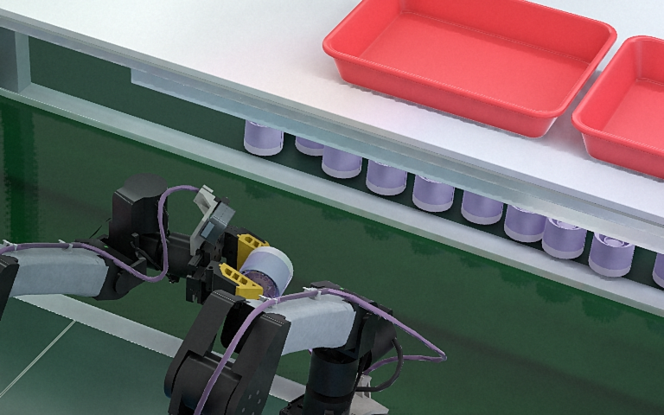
Input: Pick the farther one: pixel (371,226) or the red tray at pixel (505,54).
Output: pixel (371,226)
Input: Which has the lower depth value, pixel (434,411) or pixel (21,38)?
Output: pixel (434,411)
Input: Given pixel (60,251) and pixel (218,297), return the one farther from the camera.
Output: pixel (60,251)
Input: Estimate, in the real 3D scene, the distance from the red tray at pixel (505,54) to pixel (21,38). (Unit: meters)
Output: 1.03 m
